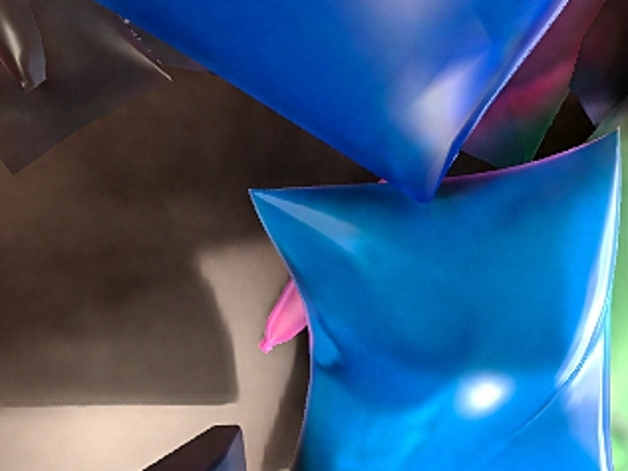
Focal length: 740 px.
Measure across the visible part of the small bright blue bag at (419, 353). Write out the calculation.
Physical span ≈ 4.2 cm
Opposite edges: (310, 358), (609, 345)
Span in pixels = √((609 - 310)² + (358 - 345)²) = 299 px
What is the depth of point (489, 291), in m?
0.092
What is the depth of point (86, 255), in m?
0.109
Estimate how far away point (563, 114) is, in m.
0.119
